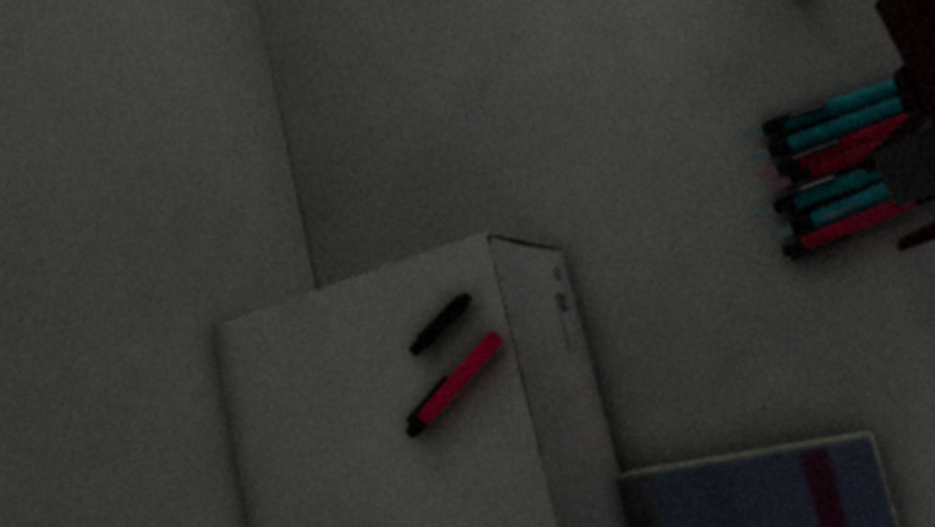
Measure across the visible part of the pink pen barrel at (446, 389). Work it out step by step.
Physical size: about 7.9 cm
Edges: (407, 433), (496, 333)
Size in pixels = sqrt((496 - 407)^2 + (433 - 333)^2) = 134 px
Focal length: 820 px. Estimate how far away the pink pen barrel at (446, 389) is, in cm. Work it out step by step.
Distance = focal length * physical size / size in pixels = 820 * 7.9 / 134 = 48.3 cm
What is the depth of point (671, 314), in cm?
54.6
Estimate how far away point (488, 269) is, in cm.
46.7
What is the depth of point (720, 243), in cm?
53.6
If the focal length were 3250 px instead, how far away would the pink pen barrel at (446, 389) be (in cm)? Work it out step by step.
Distance = focal length * physical size / size in pixels = 3250 * 7.9 / 134 = 191.6 cm
